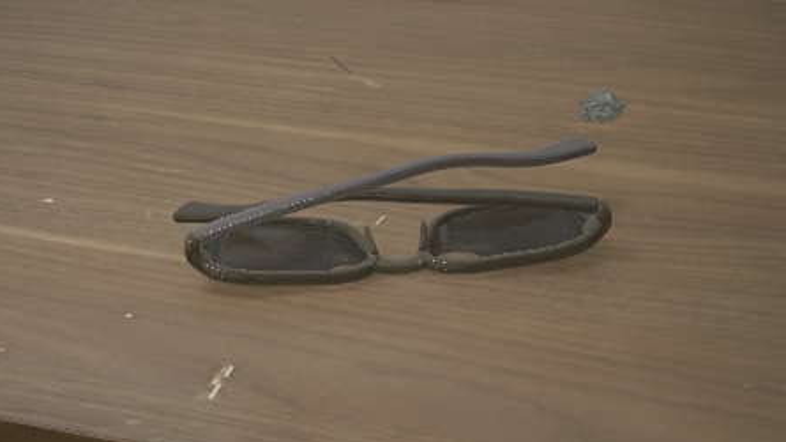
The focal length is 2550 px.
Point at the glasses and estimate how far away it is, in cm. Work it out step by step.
Location: (537, 239)
Endpoints: (185, 254), (595, 196)
Apparent span = √((595 - 185)² + (254 - 196)²) = 414 px
Actual span ≈ 13.4 cm
Depth = focal length × actual span / apparent span = 2550 × 13.4 / 414 = 82.5 cm
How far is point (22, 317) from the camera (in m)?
0.815
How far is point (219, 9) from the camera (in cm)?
104.7
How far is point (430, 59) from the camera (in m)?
0.986
